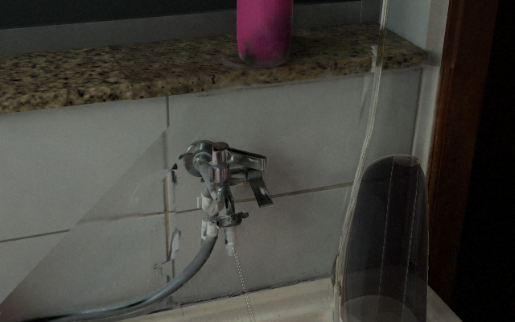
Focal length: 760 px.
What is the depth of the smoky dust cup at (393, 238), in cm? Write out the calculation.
True size ≈ 10.0 cm
Opposite edges: (347, 238), (427, 238)
Size in pixels = 427 - 347 = 80 px
Distance from the camera = focal length · true size / size in pixels = 760 · 10.0 / 80 = 95.0 cm
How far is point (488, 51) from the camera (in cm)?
100.2
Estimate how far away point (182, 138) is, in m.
0.919
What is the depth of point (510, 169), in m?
1.892
